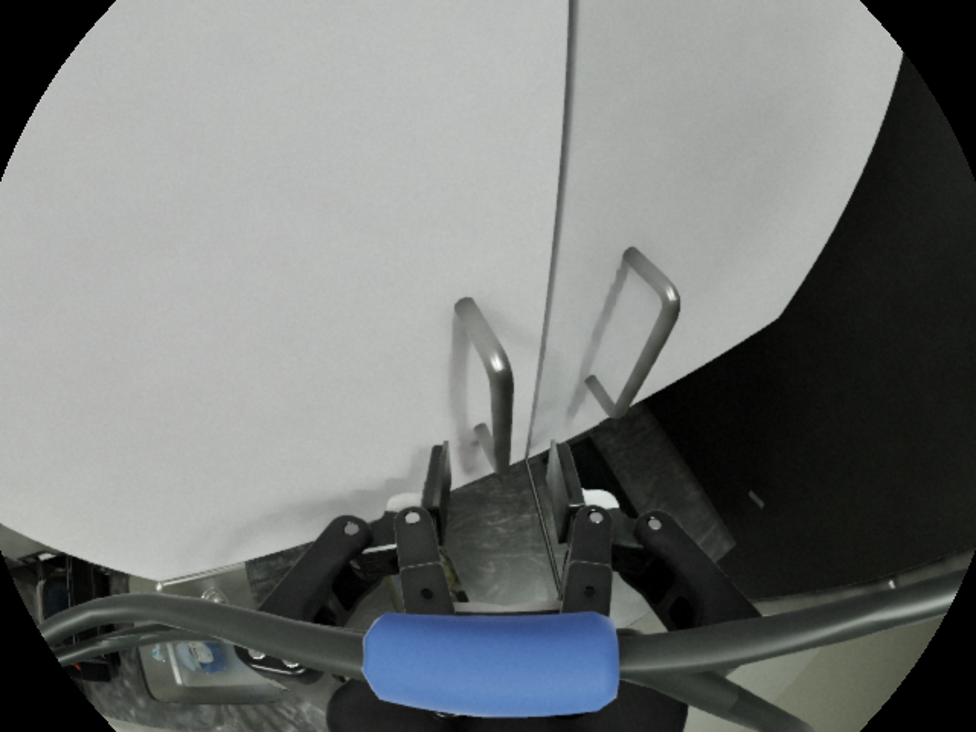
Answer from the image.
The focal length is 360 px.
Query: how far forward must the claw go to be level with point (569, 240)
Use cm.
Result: 0.8 cm forward.
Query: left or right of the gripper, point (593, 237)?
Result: Going by the photo, right.
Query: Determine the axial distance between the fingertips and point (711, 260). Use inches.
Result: Looks like 2.5 in.
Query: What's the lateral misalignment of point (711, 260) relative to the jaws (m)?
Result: Probably 0.124 m right.
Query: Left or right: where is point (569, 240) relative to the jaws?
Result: Looks like right.
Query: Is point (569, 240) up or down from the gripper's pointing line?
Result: Move up.
